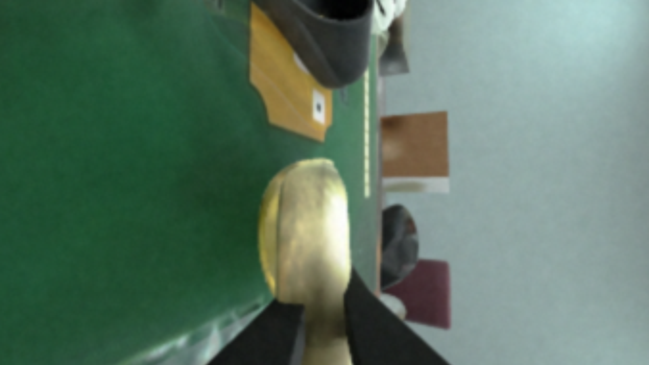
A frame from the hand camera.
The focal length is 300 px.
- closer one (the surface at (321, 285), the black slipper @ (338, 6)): The surface at (321, 285).
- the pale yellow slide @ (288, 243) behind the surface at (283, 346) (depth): 0.8 in.
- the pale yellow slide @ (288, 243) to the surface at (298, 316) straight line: 0.7 in.
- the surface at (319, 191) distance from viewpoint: 3.5 in.
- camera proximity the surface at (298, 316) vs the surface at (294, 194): The surface at (298, 316).
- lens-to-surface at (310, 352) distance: 2.9 in.
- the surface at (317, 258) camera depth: 3.0 in.
